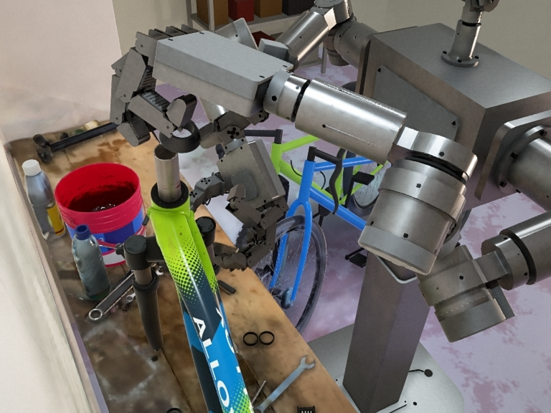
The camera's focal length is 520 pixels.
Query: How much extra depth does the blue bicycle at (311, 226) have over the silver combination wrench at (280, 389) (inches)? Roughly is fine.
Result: The blue bicycle at (311, 226) sits 41 inches further back.
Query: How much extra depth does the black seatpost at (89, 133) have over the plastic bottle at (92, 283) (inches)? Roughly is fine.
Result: The black seatpost at (89, 133) sits 21 inches further back.
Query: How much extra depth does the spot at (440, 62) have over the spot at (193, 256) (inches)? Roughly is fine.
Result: The spot at (440, 62) sits 11 inches further back.
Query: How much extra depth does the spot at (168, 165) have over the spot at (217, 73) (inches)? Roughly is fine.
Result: The spot at (168, 165) sits 6 inches further back.
